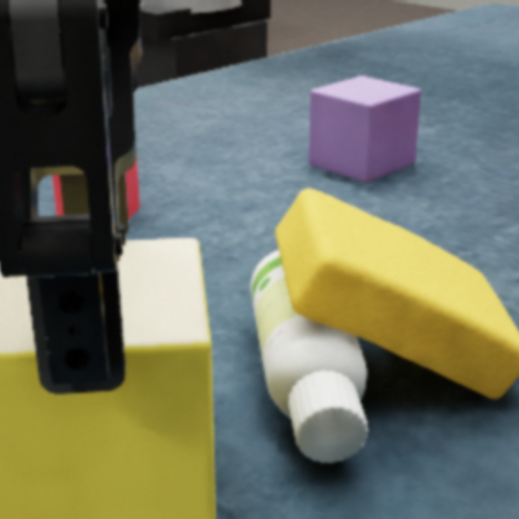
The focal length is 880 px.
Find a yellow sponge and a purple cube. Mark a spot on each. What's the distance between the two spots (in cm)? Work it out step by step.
Yellow sponge: pixel (400, 271), depth ≈ 33.0 cm
Purple cube: pixel (375, 136), depth ≈ 54.7 cm
Difference in the image plane ≈ 8.5 cm
Depth difference = 54.7 - 33.0 = 21.7 cm
Straight-line distance = √(difference in the image plane² + depth difference²) = √(8.5² + 21.7²) = 23.3 cm
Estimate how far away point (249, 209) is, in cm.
52.1
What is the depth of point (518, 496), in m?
0.30
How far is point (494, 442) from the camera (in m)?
0.32
